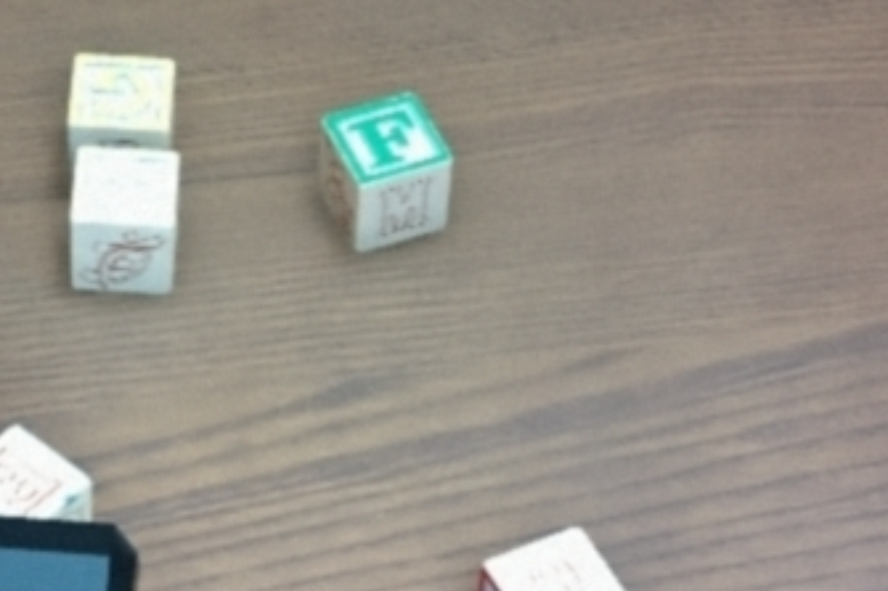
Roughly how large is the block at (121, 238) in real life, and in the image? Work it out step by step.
Actual size ≈ 4.2 cm
Opposite edges: (119, 291), (127, 148)
Apparent size = √((127 - 119)² + (291 - 148)²) = 143 px
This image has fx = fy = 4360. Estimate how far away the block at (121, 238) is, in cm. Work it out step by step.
Distance = focal length × actual size / apparent size = 4360 × 4.2 / 143 = 128.1 cm
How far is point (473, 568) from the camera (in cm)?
120.9
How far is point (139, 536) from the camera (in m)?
1.214
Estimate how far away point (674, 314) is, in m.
1.275
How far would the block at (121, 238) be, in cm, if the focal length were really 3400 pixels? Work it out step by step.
Distance = focal length × actual size / apparent size = 3400 × 4.2 / 143 = 99.9 cm
